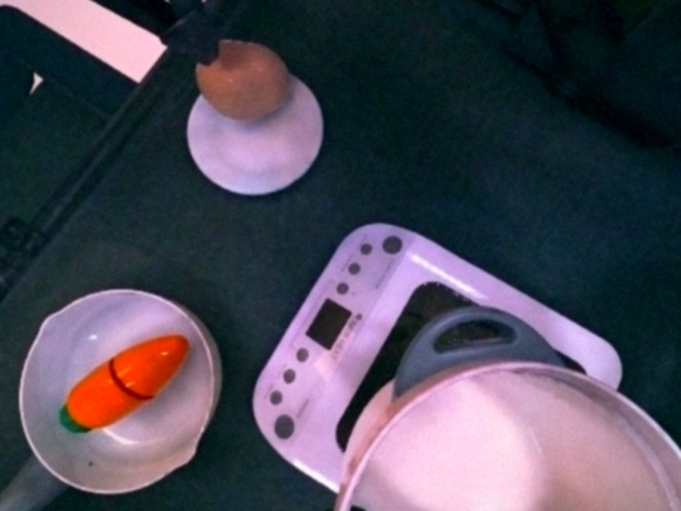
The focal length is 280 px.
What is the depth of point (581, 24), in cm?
19.6
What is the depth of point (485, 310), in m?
0.096
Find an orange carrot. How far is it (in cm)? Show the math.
Location: (92, 411)
Opposite edges: (84, 376), (118, 421)
Apparent size = √((118 - 84)² + (421 - 376)²) = 56 px
Actual size ≈ 3.3 cm
Distance from the camera = focal length × actual size / apparent size = 280 × 3.3 / 56 = 16.5 cm
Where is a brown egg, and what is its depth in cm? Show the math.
Location: (259, 73)
Opposite edges: (212, 109), (271, 50)
Apparent size = √((271 - 212)² + (109 - 50)²) = 83 px
Actual size ≈ 5.4 cm
Distance from the camera = focal length × actual size / apparent size = 280 × 5.4 / 83 = 18.2 cm
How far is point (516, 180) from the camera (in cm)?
20.9
